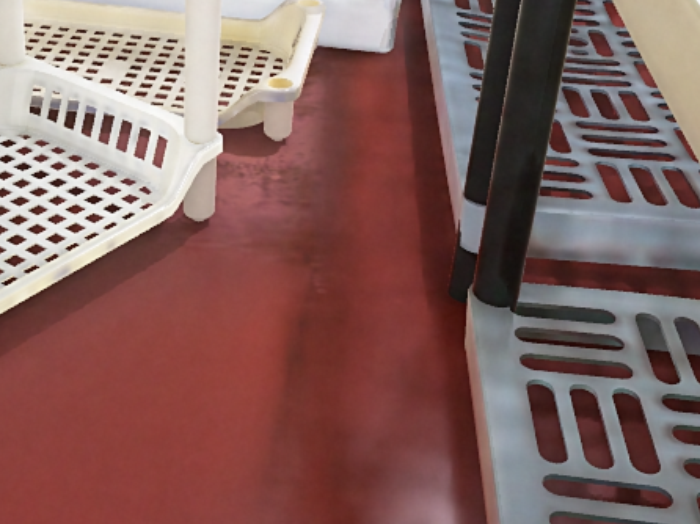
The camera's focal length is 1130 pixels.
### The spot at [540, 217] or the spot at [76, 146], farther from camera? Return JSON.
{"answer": "spot at [76, 146]"}

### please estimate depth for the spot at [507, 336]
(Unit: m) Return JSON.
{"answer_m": 0.537}

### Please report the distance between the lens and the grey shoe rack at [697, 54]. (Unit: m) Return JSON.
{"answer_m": 0.248}

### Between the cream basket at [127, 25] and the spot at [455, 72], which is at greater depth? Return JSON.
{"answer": "cream basket at [127, 25]"}

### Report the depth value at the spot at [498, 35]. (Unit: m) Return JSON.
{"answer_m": 0.557}

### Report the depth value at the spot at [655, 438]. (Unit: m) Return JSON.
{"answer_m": 0.488}

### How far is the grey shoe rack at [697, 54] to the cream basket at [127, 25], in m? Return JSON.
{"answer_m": 0.737}

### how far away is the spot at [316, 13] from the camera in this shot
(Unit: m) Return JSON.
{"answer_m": 0.880}

